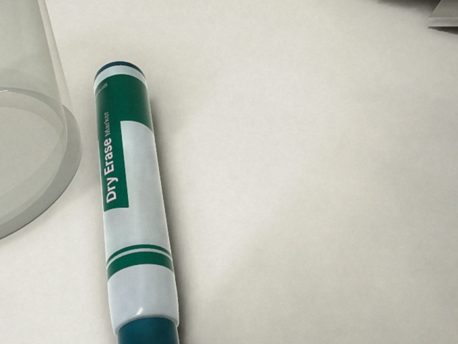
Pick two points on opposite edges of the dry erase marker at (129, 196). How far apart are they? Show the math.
Real size ≈ 1.7 cm
Edge pixels: (102, 200), (162, 193)
Apparent size = √((162 − 102)² + (200 − 193)²) = 60 px
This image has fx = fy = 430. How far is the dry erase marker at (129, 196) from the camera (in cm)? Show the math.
Depth = focal length × real size / apparent size = 430 × 1.7 / 60 = 12.2 cm
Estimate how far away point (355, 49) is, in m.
0.19
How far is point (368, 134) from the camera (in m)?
0.15
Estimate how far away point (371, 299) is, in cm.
11.5
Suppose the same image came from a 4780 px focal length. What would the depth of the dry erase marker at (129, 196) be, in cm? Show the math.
Depth = focal length × real size / apparent size = 4780 × 1.7 / 60 = 135.4 cm
